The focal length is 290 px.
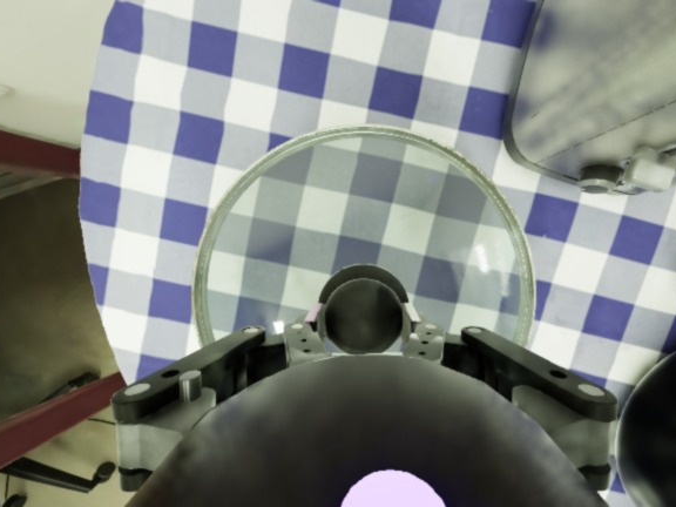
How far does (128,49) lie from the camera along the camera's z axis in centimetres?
28.1

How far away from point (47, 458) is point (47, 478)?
0.21 metres

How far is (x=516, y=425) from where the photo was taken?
3.2cm

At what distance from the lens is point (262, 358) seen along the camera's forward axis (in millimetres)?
123

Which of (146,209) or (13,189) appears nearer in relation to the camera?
(146,209)

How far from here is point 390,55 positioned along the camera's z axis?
10.15 inches

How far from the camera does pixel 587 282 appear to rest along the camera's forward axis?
0.26m

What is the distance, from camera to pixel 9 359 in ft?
3.98

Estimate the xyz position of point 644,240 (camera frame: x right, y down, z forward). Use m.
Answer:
(0.302, -0.013, 0.252)

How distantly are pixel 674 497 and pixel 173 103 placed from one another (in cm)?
55.1

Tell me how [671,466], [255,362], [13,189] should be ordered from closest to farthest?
[255,362]
[671,466]
[13,189]

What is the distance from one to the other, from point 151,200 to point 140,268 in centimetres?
6.9

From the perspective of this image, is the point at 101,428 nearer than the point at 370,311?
No

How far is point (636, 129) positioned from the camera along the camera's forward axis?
0.15 m

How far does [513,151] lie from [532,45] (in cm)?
8.3

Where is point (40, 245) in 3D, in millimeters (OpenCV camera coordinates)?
(-1058, -26, 1144)

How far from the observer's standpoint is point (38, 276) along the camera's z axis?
1159mm
